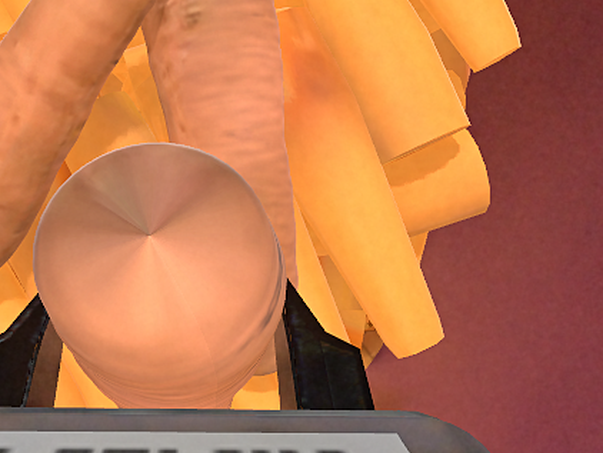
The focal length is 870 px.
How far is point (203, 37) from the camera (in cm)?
28.4
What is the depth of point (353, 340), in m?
0.405
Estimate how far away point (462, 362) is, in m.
0.375
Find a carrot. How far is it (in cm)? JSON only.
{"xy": [132, 302], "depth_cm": 13.2}
